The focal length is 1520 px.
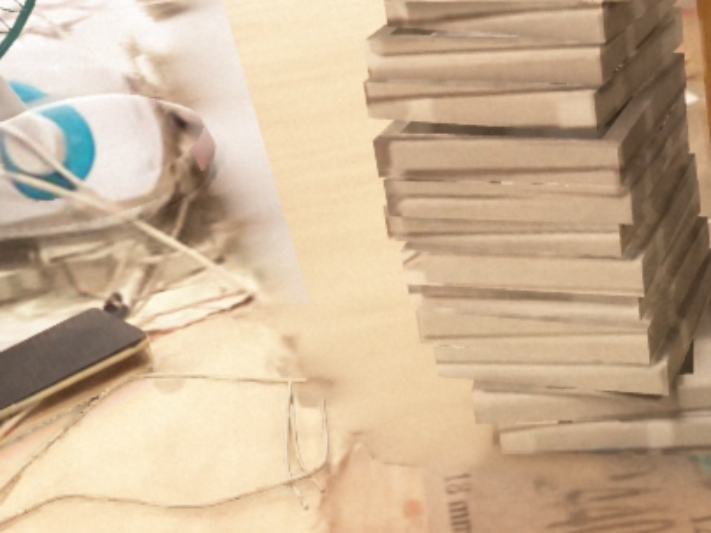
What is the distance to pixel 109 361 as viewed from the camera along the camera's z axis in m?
0.88

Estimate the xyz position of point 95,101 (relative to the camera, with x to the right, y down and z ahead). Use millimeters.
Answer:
(-200, -128, 1190)

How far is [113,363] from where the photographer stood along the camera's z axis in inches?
34.72

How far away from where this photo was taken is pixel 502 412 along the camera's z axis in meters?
0.75

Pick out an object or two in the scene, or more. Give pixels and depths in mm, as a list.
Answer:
- black rectangular slab (9, 410): 845 mm

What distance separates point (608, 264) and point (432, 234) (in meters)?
0.09

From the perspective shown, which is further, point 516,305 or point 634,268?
point 516,305

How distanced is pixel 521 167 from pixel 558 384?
4.70 inches

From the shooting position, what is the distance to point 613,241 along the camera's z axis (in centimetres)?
68.8

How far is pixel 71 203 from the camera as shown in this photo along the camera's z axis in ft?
3.55

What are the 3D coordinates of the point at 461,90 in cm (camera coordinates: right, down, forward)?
(4.9, -8.2, 70.3)

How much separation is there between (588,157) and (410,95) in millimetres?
98

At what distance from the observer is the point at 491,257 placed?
714 mm

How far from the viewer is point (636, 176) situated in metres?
0.68

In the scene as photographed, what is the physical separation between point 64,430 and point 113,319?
91mm

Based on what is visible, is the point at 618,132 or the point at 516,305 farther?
the point at 516,305

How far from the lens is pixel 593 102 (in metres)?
0.67

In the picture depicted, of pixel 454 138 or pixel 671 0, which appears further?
pixel 671 0
